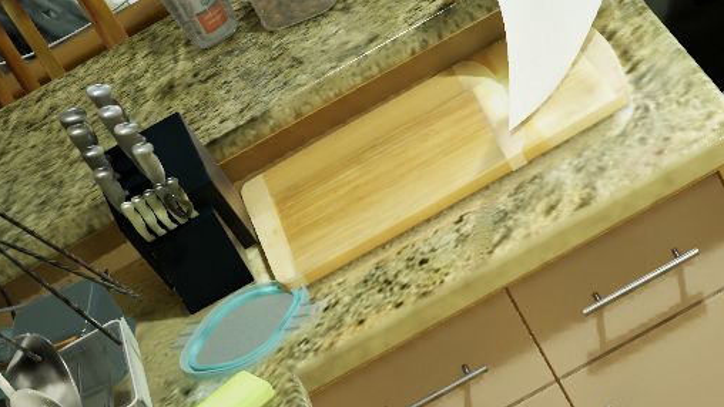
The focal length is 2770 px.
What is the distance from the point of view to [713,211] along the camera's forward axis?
10.505 ft

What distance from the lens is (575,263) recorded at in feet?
10.488

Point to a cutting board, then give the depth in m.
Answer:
(438,138), 3.410 m

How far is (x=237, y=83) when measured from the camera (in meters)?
3.628

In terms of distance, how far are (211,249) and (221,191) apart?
0.072 m

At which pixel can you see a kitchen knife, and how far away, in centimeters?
(144, 148), 321.7 centimeters

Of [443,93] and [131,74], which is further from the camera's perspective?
[131,74]

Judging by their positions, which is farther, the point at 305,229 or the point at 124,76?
the point at 124,76

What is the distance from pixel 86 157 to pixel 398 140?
43.5cm

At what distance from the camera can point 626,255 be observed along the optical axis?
3204 millimetres

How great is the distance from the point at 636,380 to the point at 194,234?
55.7cm

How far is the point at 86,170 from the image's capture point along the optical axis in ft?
11.907

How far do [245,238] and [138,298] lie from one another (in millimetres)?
256

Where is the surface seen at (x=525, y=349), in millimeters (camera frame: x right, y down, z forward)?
(190, 170, 3229)

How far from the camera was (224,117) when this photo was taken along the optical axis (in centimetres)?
355.4

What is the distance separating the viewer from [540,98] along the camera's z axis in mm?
3343

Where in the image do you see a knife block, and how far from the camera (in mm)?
(194, 256), 3347 mm

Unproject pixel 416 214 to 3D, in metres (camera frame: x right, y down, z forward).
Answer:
(0.065, 0.013, 3.278)

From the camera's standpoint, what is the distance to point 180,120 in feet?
11.007

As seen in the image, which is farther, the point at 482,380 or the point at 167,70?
the point at 167,70
